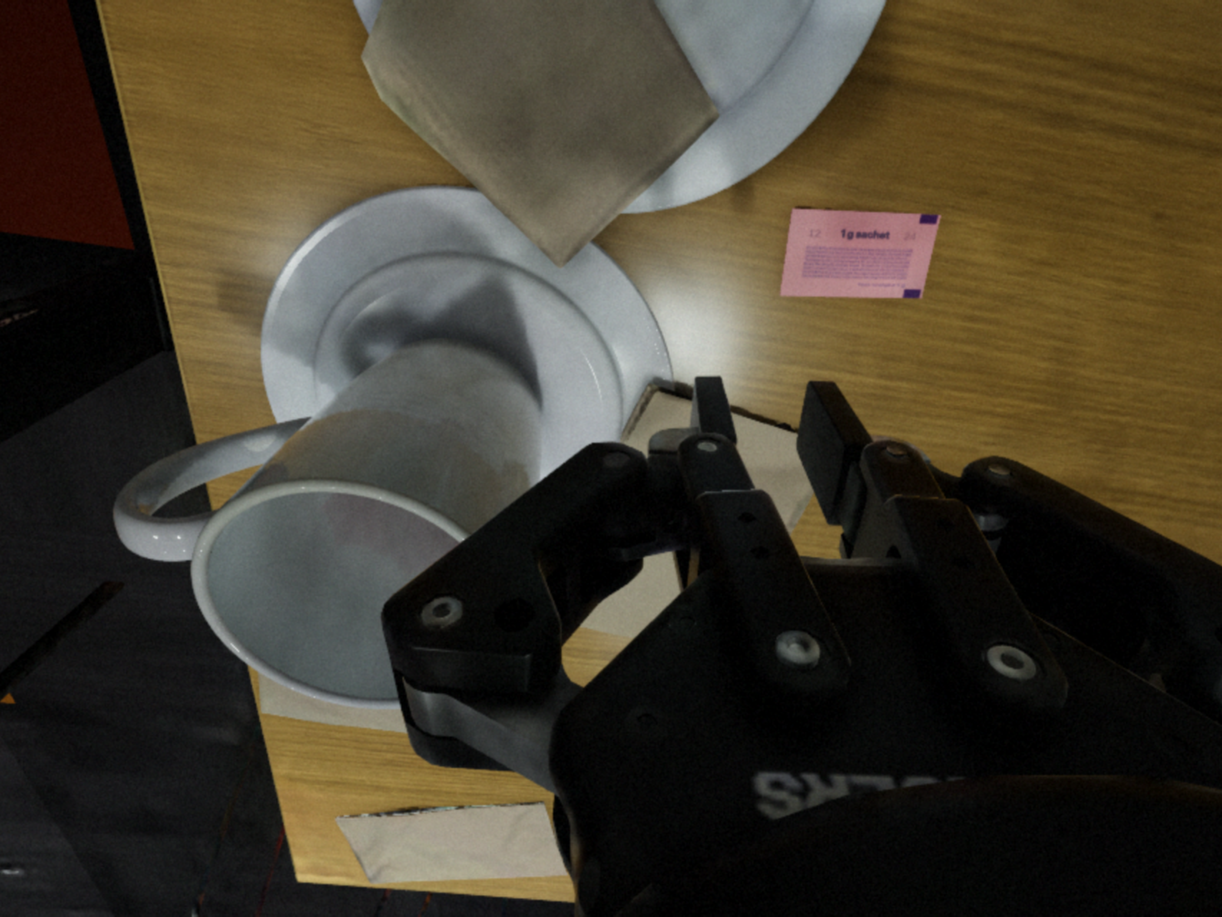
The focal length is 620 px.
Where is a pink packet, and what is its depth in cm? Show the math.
Position in the image: (866, 258)
Edges: (786, 252), (931, 258)
Size in the image = √((931 - 786)² + (258 - 252)²) = 145 px
Real size ≈ 6.0 cm
Distance = focal length · real size / size in the image = 620 · 6.0 / 145 = 25.7 cm
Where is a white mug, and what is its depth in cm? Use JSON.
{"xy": [381, 446], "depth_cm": 17.3}
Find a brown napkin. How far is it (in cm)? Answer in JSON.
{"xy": [540, 123], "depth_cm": 22.1}
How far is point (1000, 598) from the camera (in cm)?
8.3
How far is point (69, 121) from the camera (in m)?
0.906
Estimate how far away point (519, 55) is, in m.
0.210
